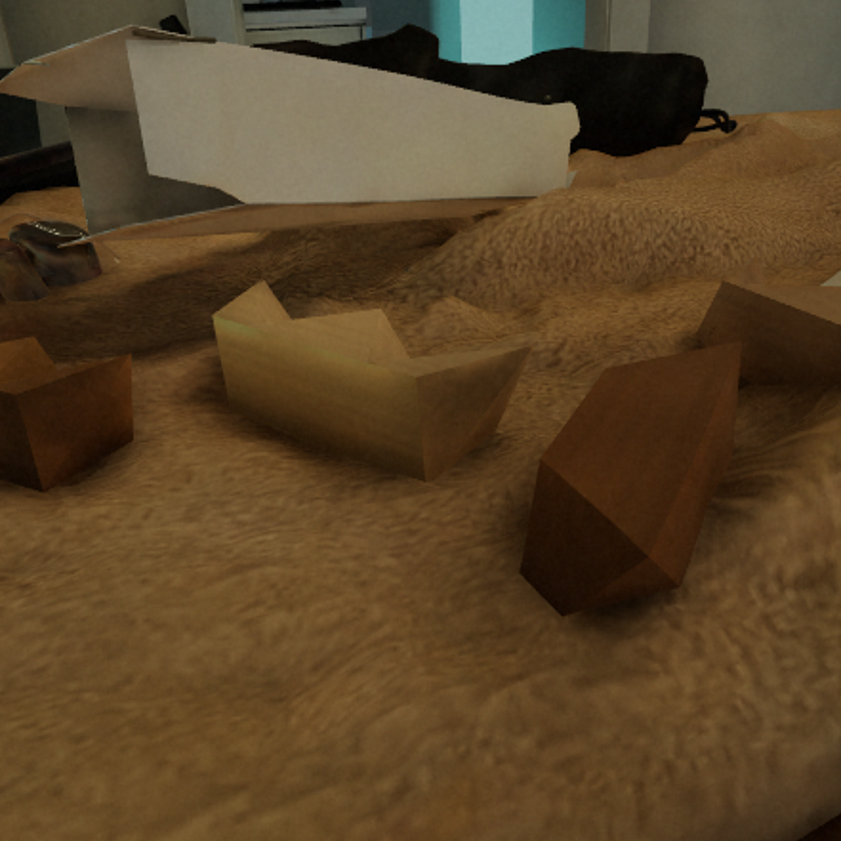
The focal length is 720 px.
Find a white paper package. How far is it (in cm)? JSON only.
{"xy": [229, 138], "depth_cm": 17.1}
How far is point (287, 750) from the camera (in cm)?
8.0
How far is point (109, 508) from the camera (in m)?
0.13
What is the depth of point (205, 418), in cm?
15.8
